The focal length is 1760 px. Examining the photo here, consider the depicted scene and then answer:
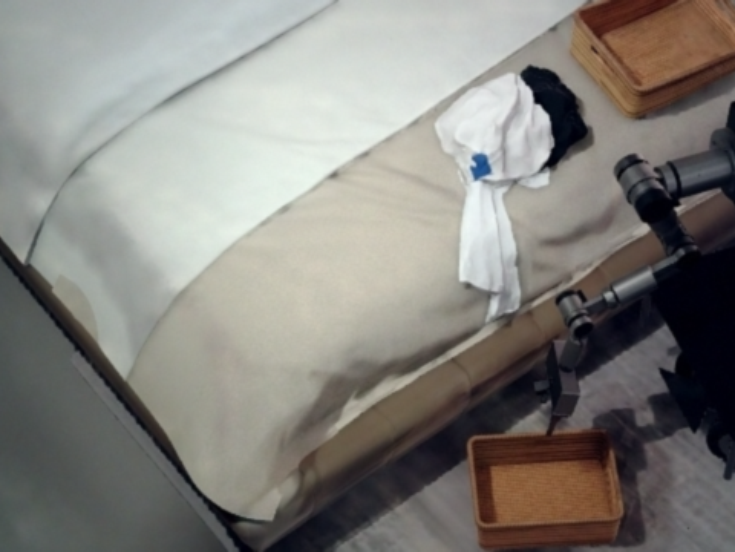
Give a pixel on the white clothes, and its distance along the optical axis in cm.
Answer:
[489, 124], 415.4 cm

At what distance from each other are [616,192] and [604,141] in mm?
130

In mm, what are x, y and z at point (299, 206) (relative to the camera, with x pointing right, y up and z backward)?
(-160, 163, -4126)

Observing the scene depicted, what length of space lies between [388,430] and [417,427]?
8.1cm

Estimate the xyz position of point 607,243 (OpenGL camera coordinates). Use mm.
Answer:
(585, 80, -4307)

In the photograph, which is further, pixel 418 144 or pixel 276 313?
pixel 418 144

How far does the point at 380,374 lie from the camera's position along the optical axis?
4041 millimetres

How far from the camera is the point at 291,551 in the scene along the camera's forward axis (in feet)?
13.484

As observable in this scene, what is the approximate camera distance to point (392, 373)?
4.060m

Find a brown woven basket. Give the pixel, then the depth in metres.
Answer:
(702, 43), 4.448 metres

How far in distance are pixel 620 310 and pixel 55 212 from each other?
56.30 inches

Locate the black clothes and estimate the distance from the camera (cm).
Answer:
[553,105], 425.3 cm

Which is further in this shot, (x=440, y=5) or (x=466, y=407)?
(x=440, y=5)

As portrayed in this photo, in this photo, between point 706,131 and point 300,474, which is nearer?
point 300,474

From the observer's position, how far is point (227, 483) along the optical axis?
3.867 metres

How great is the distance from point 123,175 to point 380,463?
0.925 meters

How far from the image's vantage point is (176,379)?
13.115 feet

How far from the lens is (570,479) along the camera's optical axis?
420.5 centimetres

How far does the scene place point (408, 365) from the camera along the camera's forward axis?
407.0 cm

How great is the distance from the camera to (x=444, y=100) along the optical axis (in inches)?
170.91
